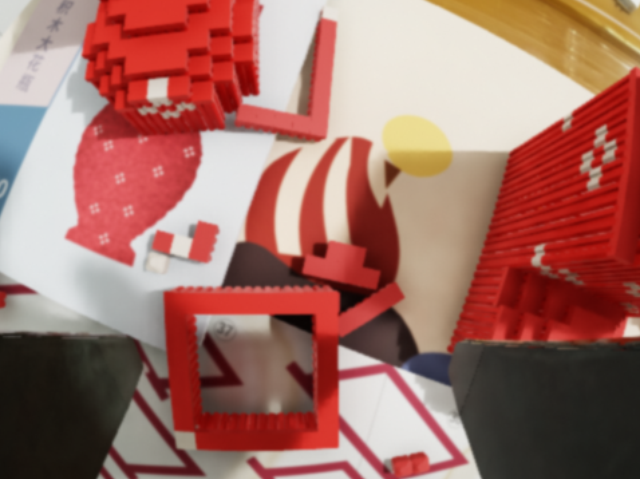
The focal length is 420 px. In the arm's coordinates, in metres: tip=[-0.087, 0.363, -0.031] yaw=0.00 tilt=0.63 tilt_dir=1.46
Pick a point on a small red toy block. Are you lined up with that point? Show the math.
Small red toy block: pixel (334, 268)
Spot straight below the gripper: (290, 317)
Gap right in the image: about 0.016 m
Gap up in the image: about 0.018 m
Image right, in the arm's axes = (cos(yaw), sin(yaw)) = (cos(0.00), sin(0.00)) = (1.000, 0.000)
Image up, in the arm's axes = (-sin(yaw), cos(yaw)) = (0.000, 1.000)
Move = gap right * image right + gap up * image up = 0.016 * (1.000, 0.000) + 0.018 * (0.000, 1.000) = (0.016, 0.018) m
Goal = tip + move = (-0.087, 0.363) + (0.016, 0.018) = (-0.071, 0.381) m
Distance to move = sqrt(0.016^2 + 0.018^2) = 0.024 m
Lined up (within 0.02 m)? 0.024 >= 0.02, so no
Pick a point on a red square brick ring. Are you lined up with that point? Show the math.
Red square brick ring: pixel (244, 431)
Spot straight below the gripper: (290, 317)
Gap right in the image: about -0.016 m
Gap up in the image: about -0.038 m
Image right, in the arm's axes = (cos(yaw), sin(yaw)) = (cos(0.00), sin(0.00)) = (1.000, 0.000)
Image up, in the arm's axes = (-sin(yaw), cos(yaw)) = (0.000, 1.000)
Move = gap right * image right + gap up * image up = -0.016 * (1.000, 0.000) + (-0.038) * (0.000, 1.000) = (-0.016, -0.038) m
Goal = tip + move = (-0.087, 0.363) + (-0.016, -0.038) = (-0.103, 0.325) m
Distance to move = sqrt((-0.016)^2 + (-0.038)^2) = 0.041 m
Lined up (within 0.02 m)? 0.041 >= 0.02, so no
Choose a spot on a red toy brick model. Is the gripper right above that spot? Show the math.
Red toy brick model: pixel (194, 28)
Spot straight below the gripper: (290, 317)
Gap right in the image: about -0.032 m
Gap up in the image: about 0.092 m
Image right, in the arm's axes = (cos(yaw), sin(yaw)) = (cos(0.00), sin(0.00)) = (1.000, 0.000)
Image up, in the arm's axes = (-sin(yaw), cos(yaw)) = (0.000, 1.000)
Move = gap right * image right + gap up * image up = -0.032 * (1.000, 0.000) + 0.092 * (0.000, 1.000) = (-0.032, 0.092) m
Goal = tip + move = (-0.087, 0.363) + (-0.032, 0.092) = (-0.119, 0.455) m
Distance to move = sqrt((-0.032)^2 + 0.092^2) = 0.097 m
Lined up (within 0.02 m)? 0.097 >= 0.02, so no
